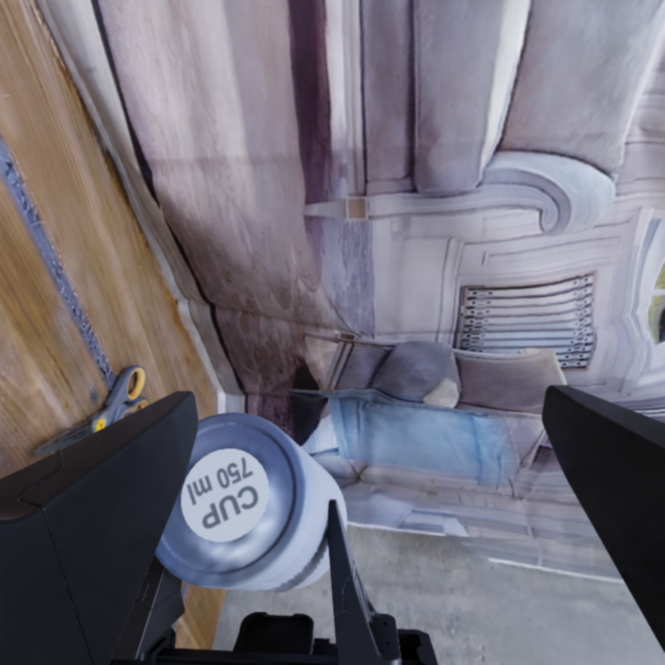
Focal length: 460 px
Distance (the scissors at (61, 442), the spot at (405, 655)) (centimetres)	34.3
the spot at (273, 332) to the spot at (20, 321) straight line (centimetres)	33.2
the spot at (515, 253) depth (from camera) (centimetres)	54.5
